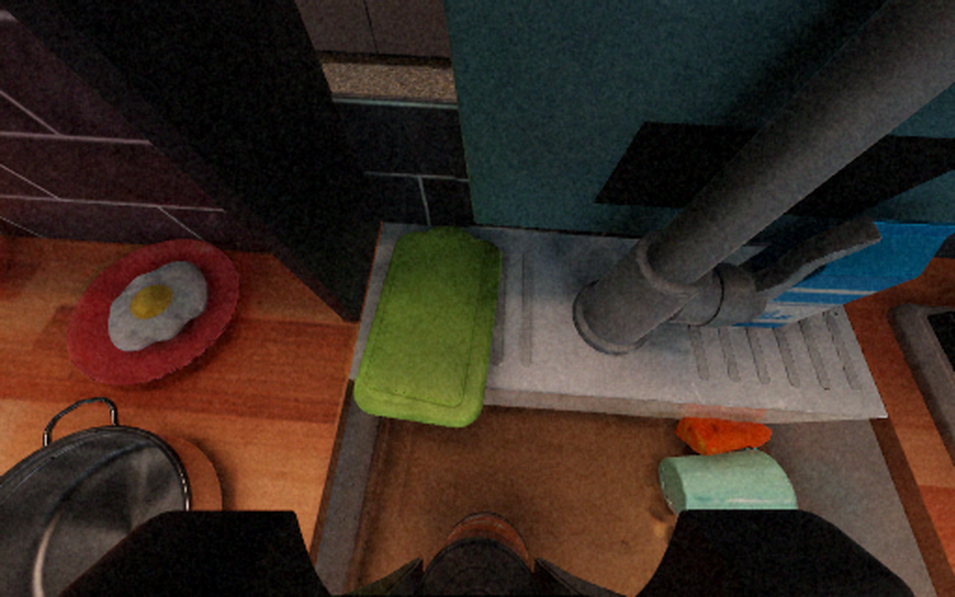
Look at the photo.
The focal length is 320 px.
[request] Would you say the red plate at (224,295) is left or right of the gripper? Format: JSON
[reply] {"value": "left"}
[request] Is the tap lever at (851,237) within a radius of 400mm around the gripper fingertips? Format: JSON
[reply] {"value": true}
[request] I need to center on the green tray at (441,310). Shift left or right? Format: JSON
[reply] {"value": "left"}
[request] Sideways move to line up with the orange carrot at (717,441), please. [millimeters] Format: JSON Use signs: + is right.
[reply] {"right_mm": 172}
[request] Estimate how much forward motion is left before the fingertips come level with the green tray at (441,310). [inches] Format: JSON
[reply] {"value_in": 3.6}
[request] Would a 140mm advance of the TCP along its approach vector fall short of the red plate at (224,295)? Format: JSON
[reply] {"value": false}
